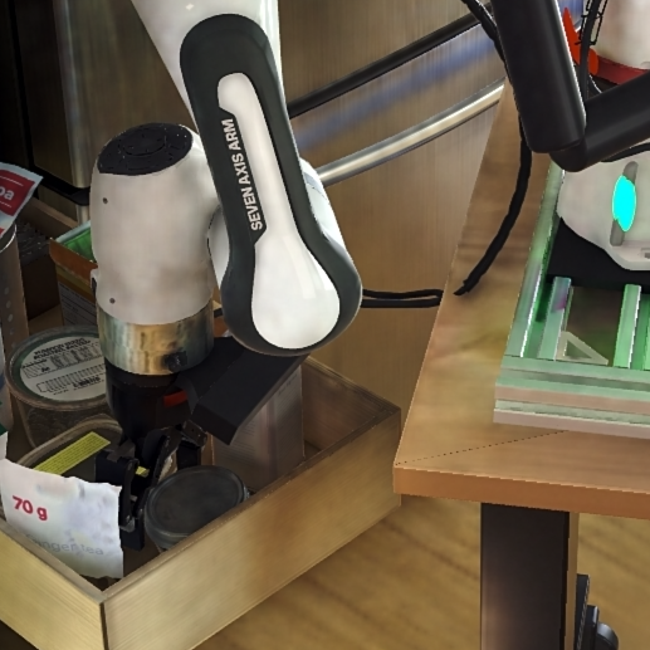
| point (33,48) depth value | 1.9 m. |
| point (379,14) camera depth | 2.2 m. |
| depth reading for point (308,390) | 1.8 m. |
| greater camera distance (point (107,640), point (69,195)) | Point (69,195). |
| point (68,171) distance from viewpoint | 2.0 m. |
